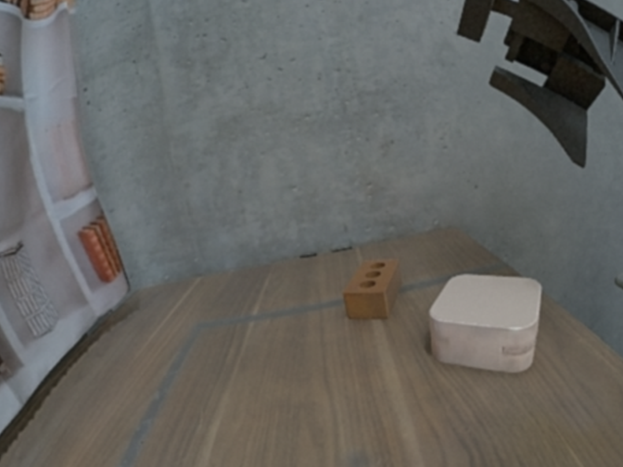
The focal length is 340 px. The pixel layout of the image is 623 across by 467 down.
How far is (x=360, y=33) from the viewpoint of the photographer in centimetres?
56.6

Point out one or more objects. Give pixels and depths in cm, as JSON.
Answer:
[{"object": "pale box", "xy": [497, 338], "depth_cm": 24.5}, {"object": "orange brown block", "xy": [385, 281], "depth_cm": 40.8}]

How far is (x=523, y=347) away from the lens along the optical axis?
0.234 m

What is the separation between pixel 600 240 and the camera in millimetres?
636

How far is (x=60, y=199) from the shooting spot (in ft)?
1.500

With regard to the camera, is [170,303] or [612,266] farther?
[612,266]

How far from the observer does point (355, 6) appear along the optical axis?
0.551 m

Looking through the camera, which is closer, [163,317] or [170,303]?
[163,317]

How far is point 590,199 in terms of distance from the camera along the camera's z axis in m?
0.612

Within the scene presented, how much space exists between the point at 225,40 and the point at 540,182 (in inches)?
28.90

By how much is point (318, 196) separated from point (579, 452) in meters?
0.584

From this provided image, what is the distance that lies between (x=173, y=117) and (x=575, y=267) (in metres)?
1.008

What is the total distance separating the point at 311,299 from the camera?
1.624 ft

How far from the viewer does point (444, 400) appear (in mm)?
244

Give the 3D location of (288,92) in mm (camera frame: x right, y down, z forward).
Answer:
(-49, -269, 605)

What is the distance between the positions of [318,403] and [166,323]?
1.111ft

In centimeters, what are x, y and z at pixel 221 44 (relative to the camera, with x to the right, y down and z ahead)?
(-18.9, -37.5, 58.5)

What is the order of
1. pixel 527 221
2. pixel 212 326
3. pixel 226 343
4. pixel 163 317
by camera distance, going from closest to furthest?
pixel 226 343 < pixel 212 326 < pixel 163 317 < pixel 527 221
